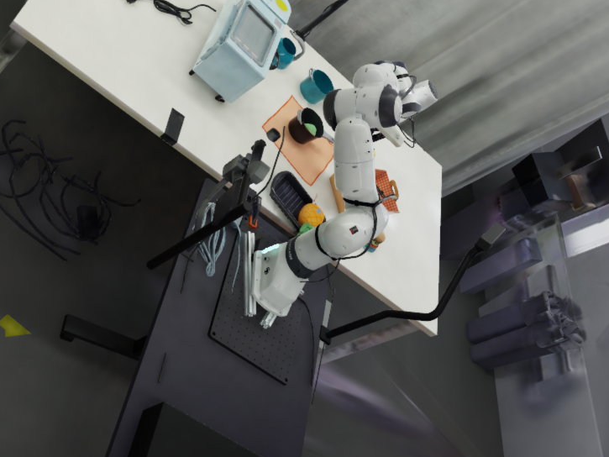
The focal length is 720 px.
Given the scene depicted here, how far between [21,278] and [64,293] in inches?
6.55

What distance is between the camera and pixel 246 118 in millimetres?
2450

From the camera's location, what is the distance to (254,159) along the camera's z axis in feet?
6.171

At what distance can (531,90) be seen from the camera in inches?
121.86

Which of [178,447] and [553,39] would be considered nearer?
[178,447]

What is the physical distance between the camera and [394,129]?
241.2 cm

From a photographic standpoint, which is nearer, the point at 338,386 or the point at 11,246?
the point at 11,246

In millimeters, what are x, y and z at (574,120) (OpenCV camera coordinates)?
(1201, -482, 3224)

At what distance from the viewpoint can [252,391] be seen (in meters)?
2.008

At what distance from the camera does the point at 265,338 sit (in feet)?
6.914

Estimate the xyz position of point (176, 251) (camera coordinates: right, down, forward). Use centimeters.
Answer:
(-33.8, 6.1, 189.1)

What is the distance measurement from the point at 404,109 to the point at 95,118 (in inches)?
55.64

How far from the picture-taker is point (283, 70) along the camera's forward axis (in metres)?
2.724

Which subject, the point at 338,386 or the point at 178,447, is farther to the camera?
the point at 338,386

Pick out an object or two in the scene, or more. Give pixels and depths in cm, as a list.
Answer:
- black tray (288, 193): 245.0 cm
- black saucepan (298, 133): 255.9 cm
- light blue toaster oven (216, 67): 226.6 cm
- teal pot (308, 86): 271.4 cm

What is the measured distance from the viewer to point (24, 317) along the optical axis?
2452mm

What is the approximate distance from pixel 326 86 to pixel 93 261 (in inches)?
44.46

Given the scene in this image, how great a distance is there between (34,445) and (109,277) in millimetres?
692
